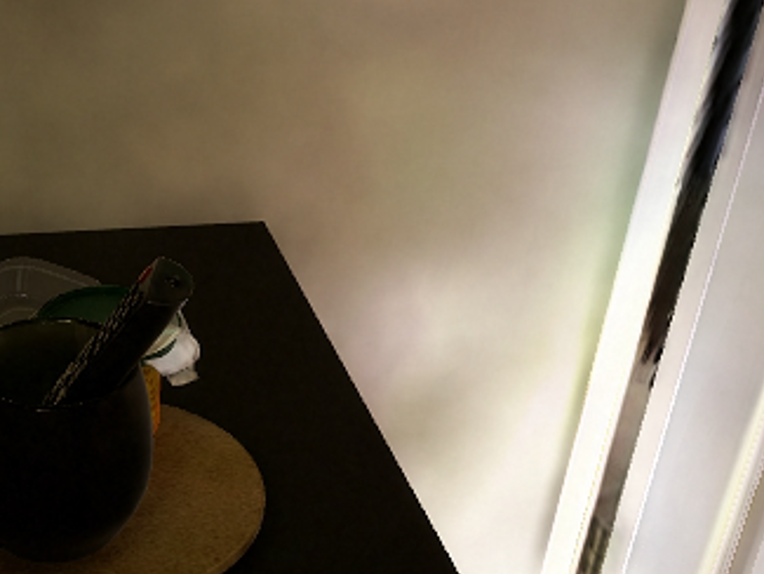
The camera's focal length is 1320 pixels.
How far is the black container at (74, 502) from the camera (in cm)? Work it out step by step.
Real size ≈ 12.7 cm
Edge pixels: (14, 554), (57, 318)
Apparent size = √((57 − 14)² + (554 − 318)²) = 240 px
Depth = focal length × real size ÷ apparent size = 1320 × 12.7 ÷ 240 = 69.8 cm
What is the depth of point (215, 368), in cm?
90.0
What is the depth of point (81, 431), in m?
0.649
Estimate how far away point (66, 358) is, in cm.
73.1
